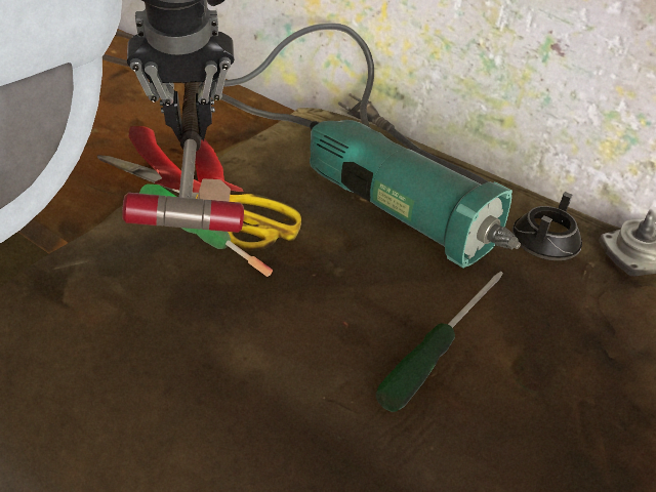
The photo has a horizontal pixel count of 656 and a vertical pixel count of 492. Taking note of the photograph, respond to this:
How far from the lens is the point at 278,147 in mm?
841

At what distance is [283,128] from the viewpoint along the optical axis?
869 mm

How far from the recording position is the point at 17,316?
24.71 inches

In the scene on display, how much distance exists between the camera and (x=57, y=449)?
1.906ft

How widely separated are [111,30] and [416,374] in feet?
1.16

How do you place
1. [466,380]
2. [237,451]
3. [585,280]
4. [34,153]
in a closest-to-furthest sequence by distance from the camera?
[34,153] → [237,451] → [466,380] → [585,280]

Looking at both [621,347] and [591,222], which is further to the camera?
[591,222]

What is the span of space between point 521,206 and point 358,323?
258mm

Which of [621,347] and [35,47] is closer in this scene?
[35,47]

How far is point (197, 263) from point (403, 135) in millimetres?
305

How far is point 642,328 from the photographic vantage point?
2.205 ft

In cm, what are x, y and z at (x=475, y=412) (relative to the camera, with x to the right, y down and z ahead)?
(11.3, 12.8, 58.3)

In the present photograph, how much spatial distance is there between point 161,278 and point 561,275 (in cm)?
37.2

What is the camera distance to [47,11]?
295mm

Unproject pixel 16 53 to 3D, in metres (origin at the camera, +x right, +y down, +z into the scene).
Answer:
(-0.120, -0.074, 0.291)

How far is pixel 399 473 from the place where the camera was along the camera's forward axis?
0.54 meters

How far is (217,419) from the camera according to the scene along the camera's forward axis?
0.56 m

